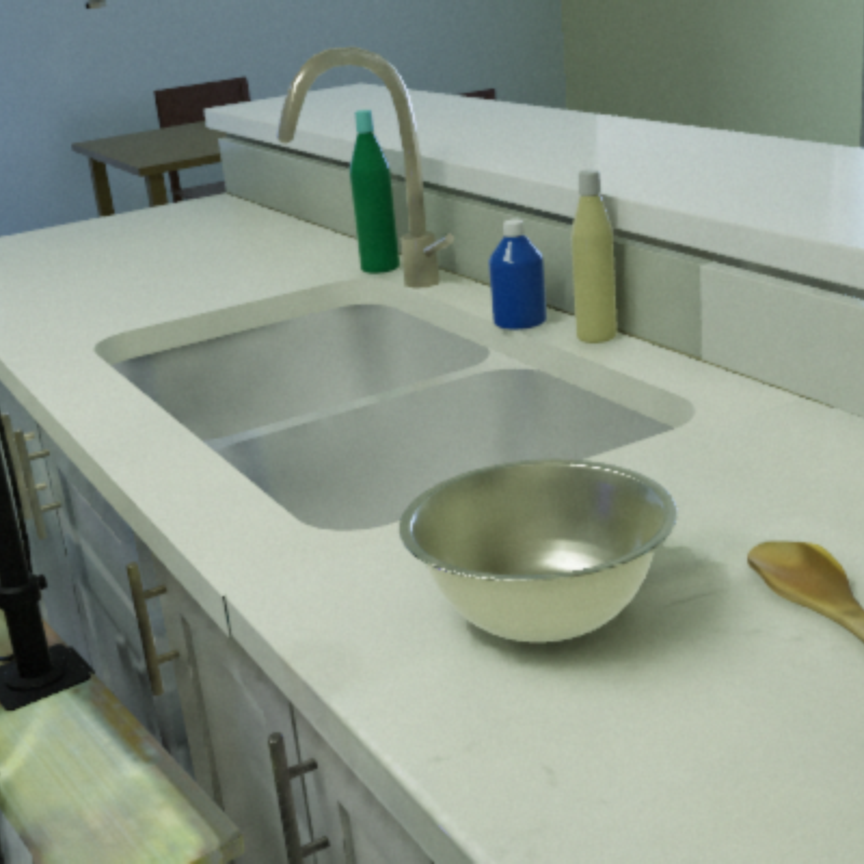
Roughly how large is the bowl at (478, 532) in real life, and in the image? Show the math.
Actual size ≈ 16.9 cm
Opposite edges: (408, 549), (653, 549)
Apparent size = 653 - 408 = 245 px
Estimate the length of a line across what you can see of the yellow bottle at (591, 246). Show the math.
Actual size ≈ 20.1 cm
Opposite edges: (588, 170), (596, 343)
Apparent size = √((596 - 588)² + (343 - 170)²) = 173 px
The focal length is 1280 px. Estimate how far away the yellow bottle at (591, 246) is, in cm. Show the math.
Distance from the camera = focal length · actual size / apparent size = 1280 · 20.1 / 173 = 148.7 cm
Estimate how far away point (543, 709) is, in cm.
83.9
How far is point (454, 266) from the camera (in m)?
1.864
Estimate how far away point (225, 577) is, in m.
1.053
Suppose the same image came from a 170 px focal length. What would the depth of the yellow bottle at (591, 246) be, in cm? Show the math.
Distance from the camera = focal length · actual size / apparent size = 170 · 20.1 / 173 = 19.8 cm
